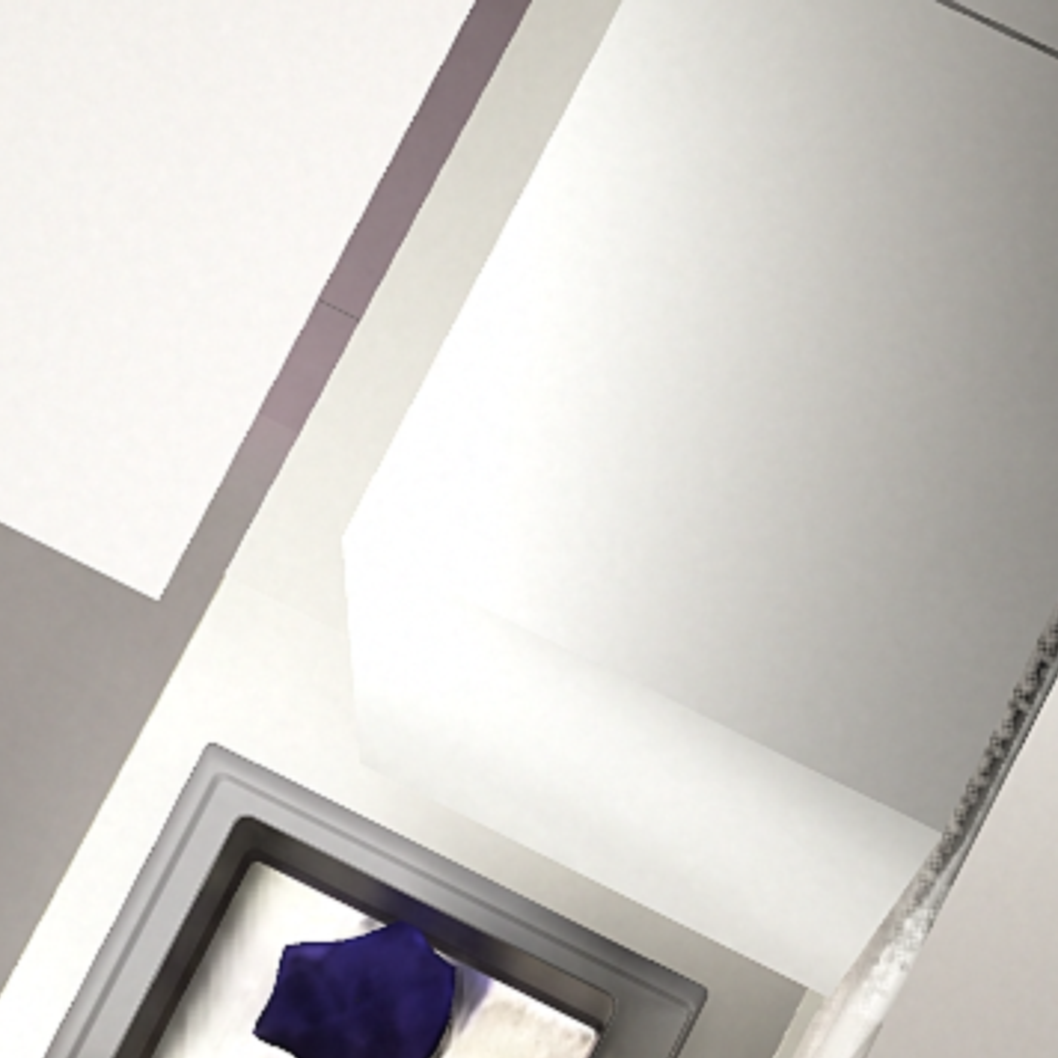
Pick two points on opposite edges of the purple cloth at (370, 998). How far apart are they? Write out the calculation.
True span ≈ 16.7 cm
Endpoints: (259, 1015), (454, 987)
Span in pixels = √((454 - 259)² + (1015 - 987)²) = 197 px
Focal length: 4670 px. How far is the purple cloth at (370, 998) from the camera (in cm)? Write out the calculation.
Distance = focal length × true span / span in pixels = 4670 × 16.7 / 197 = 395.9 cm
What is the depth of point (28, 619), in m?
4.669
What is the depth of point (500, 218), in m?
3.928
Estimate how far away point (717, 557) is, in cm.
238.4
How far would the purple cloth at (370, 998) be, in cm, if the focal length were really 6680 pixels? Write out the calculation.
Distance = focal length × true span / span in pixels = 6680 × 16.7 / 197 = 566.3 cm
